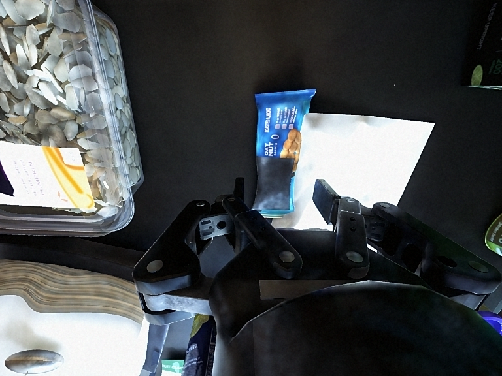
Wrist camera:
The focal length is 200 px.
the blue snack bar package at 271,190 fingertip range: 42 mm.
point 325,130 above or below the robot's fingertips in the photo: Above.
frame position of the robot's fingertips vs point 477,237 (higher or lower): Higher.
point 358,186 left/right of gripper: Right.
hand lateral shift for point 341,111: 65 mm right.
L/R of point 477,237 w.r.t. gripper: Right.
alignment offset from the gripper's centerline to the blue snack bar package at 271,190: 1 mm left, then 22 mm down.
